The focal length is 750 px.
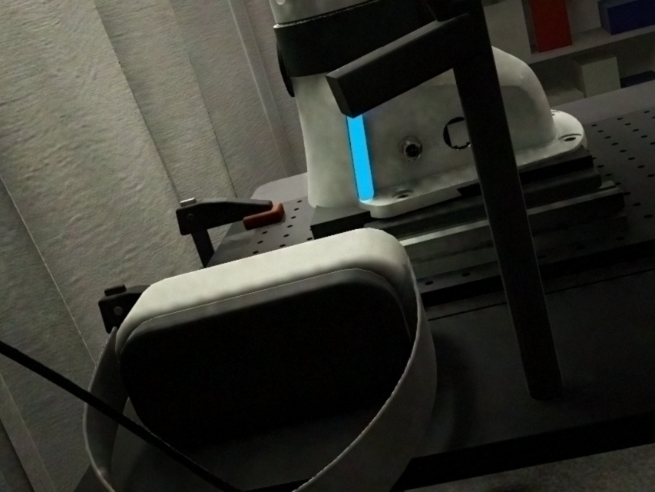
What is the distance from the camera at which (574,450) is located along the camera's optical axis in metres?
0.351

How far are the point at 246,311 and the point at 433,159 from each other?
0.211 m

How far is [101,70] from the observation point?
145.1 centimetres

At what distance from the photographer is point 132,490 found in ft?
1.334

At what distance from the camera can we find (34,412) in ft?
4.215

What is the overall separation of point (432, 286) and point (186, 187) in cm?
155.0

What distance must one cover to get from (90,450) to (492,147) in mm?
237

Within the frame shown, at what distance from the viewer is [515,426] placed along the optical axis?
360mm

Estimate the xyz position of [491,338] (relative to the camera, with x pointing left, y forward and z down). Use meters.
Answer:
(-0.096, 0.442, 0.054)

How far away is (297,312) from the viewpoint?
397 mm

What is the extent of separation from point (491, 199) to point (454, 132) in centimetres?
21.1

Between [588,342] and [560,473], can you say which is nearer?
[588,342]

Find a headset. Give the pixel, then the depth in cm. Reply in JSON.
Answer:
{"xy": [228, 379], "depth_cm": 41.4}

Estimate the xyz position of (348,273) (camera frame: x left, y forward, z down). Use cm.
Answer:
(-1.1, 40.0, 1.4)

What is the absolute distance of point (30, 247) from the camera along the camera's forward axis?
120.7 cm

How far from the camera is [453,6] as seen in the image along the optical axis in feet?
1.011

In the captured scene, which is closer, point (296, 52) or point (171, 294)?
point (171, 294)

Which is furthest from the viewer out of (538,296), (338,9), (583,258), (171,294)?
(338,9)
